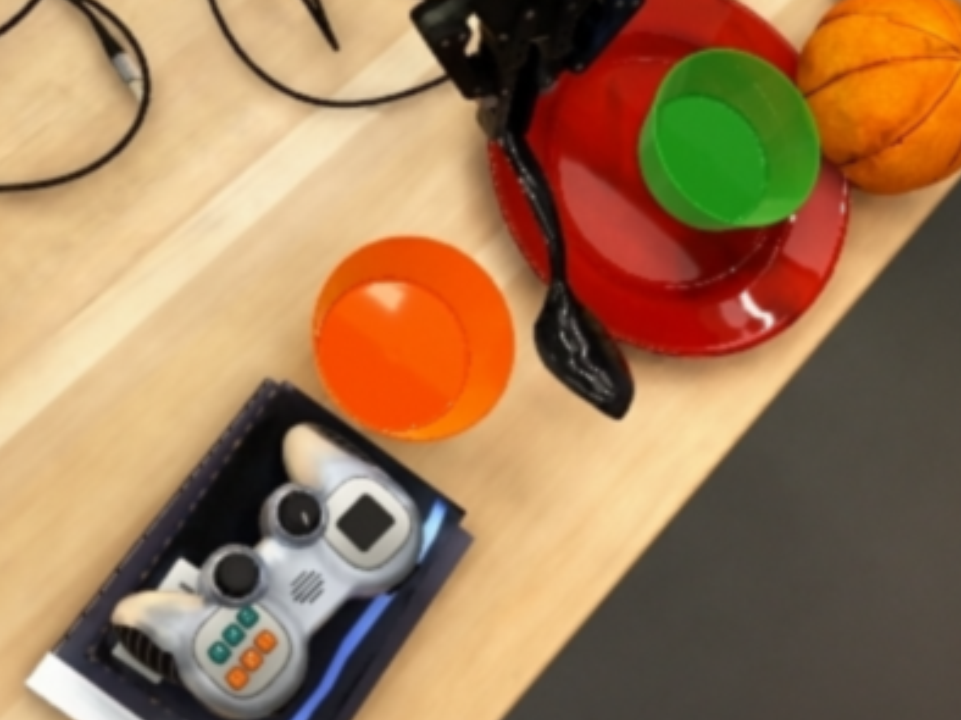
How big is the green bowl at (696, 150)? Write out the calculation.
Physical size ≈ 12.0 cm
Opposite edges: (639, 139), (818, 139)
Apparent size = 818 - 639 = 179 px
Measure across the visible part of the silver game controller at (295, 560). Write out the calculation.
Physical size ≈ 14.3 cm
Opposite edges: (174, 683), (384, 472)
Apparent size = sqrt((384 - 174)^2 + (683 - 472)^2) = 298 px
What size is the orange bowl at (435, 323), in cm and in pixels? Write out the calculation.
Physical size ≈ 11.8 cm
Opposite edges: (413, 236), (413, 441)
Apparent size = 441 - 236 = 205 px
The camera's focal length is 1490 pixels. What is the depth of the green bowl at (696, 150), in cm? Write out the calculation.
Depth = focal length * physical size / apparent size = 1490 * 12.0 / 179 = 99.9 cm
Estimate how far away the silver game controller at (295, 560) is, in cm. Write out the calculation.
Depth = focal length * physical size / apparent size = 1490 * 14.3 / 298 = 71.5 cm
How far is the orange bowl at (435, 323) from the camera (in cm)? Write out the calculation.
Depth = focal length * physical size / apparent size = 1490 * 11.8 / 205 = 85.8 cm
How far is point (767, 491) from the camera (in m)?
2.05
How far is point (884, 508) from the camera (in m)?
2.11
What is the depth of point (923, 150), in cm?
95.2
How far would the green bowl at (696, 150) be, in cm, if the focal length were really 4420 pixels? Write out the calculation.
Depth = focal length * physical size / apparent size = 4420 * 12.0 / 179 = 296.3 cm
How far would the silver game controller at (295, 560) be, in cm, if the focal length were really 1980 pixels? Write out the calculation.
Depth = focal length * physical size / apparent size = 1980 * 14.3 / 298 = 95.0 cm
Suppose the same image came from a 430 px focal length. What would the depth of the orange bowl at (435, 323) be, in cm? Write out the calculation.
Depth = focal length * physical size / apparent size = 430 * 11.8 / 205 = 24.8 cm
